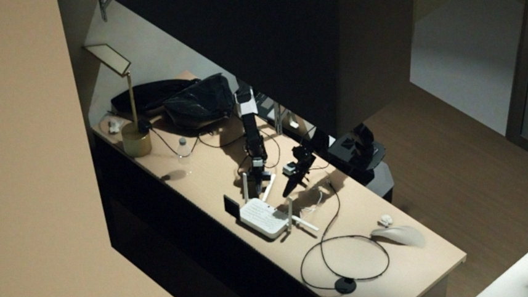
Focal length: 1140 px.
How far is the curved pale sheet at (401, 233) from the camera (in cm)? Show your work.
True span ≈ 18.2 cm
Edges: (380, 228), (425, 239)
Span in the image = √((425 − 380)² + (239 − 228)²) = 46 px
Depth = focal length × true span ÷ span in the image = 1140 × 18.2 ÷ 46 = 451.0 cm
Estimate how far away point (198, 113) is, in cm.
490.6
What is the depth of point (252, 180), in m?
4.73
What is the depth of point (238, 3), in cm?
361.4
